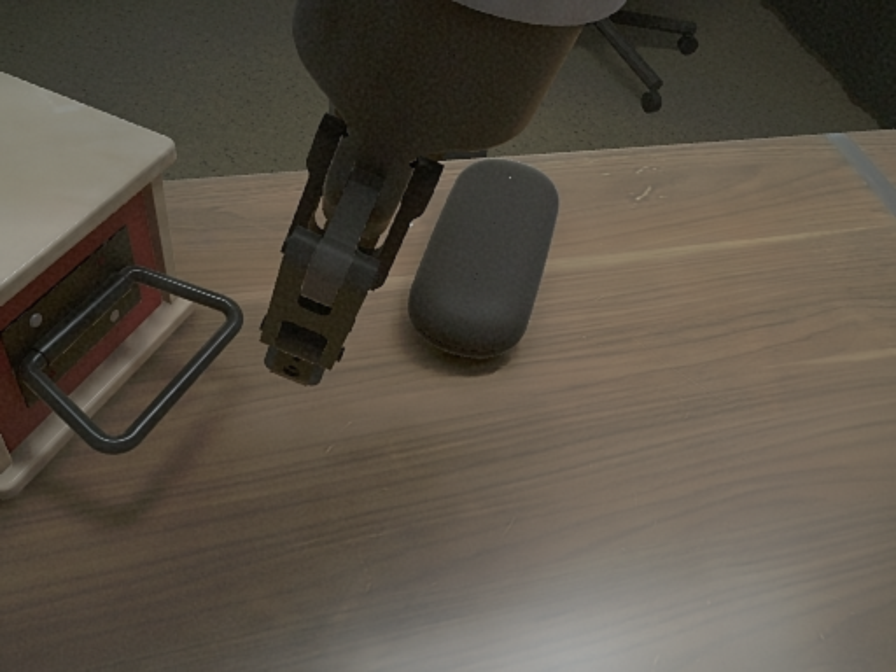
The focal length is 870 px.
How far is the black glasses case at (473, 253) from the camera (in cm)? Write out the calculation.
True size ≈ 6.8 cm
Edge pixels: (430, 239), (542, 276)
Size in the image = √((542 - 430)² + (276 - 239)²) = 118 px
Depth = focal length × true size / size in the image = 870 × 6.8 / 118 = 50.1 cm
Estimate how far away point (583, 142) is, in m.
2.175
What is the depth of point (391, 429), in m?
0.451
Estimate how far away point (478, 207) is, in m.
0.524
